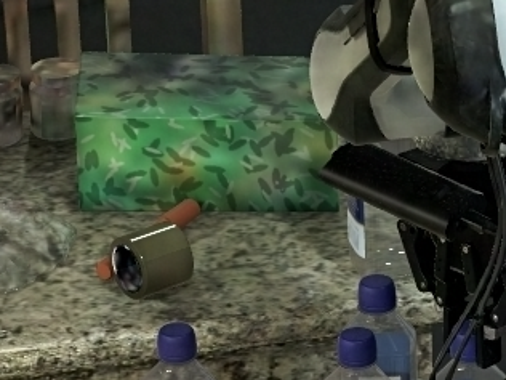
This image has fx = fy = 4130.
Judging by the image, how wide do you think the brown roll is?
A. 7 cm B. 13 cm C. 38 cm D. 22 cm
A. 7 cm
